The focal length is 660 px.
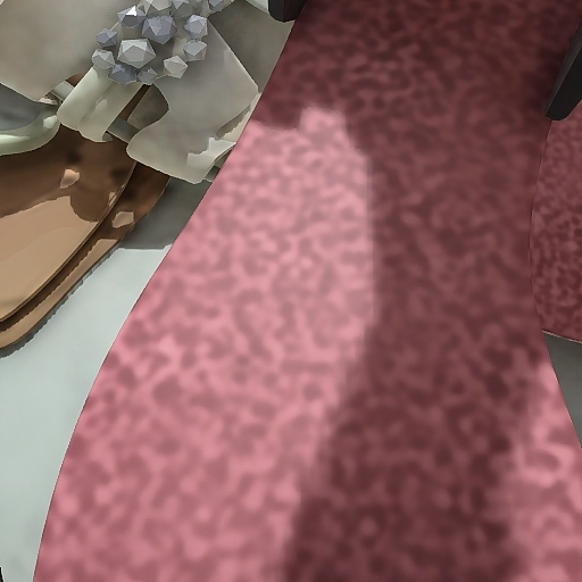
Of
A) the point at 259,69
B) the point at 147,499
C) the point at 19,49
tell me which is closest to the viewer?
the point at 147,499

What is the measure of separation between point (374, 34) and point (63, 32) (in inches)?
4.57

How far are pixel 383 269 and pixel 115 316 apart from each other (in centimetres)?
14.1

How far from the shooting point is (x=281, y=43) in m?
0.228

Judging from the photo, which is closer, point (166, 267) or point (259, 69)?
point (166, 267)

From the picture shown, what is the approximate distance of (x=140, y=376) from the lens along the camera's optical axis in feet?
0.350

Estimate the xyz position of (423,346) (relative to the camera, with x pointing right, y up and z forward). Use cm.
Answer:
(2.2, -0.9, 10.8)

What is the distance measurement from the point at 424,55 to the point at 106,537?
0.339ft

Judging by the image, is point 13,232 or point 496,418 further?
point 13,232

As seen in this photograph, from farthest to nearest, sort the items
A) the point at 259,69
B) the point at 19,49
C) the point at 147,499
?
the point at 259,69, the point at 19,49, the point at 147,499

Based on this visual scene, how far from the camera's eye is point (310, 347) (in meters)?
0.108

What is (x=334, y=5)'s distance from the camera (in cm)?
13.5

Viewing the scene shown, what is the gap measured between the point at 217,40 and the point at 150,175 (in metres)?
0.066

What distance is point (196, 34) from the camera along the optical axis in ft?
0.655

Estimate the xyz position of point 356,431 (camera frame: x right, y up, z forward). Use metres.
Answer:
(0.010, -0.022, 0.103)

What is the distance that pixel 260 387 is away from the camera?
10.6 centimetres

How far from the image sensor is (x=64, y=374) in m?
0.219

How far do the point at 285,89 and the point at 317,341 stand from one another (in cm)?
5.1

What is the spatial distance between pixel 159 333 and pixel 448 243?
5.2cm

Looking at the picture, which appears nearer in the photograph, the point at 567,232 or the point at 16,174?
the point at 567,232

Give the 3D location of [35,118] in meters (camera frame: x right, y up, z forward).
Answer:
(-0.089, 0.060, 0.231)

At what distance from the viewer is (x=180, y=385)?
106mm

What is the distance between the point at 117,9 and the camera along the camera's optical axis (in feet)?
0.659
